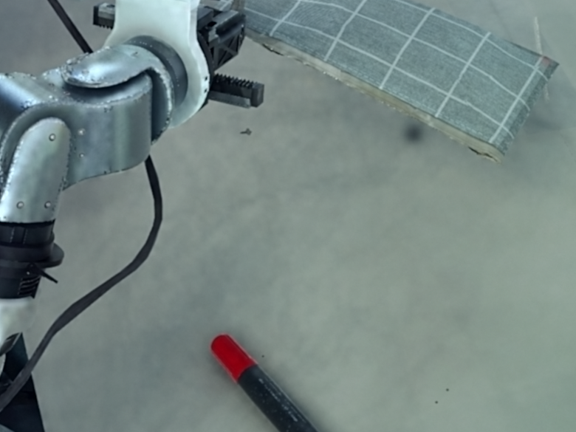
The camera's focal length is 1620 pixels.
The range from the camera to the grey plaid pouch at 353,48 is 104.6 cm.
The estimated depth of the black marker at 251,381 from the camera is 101.1 cm.
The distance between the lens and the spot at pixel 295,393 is 102.4 cm.
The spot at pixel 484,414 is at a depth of 100.3 cm.
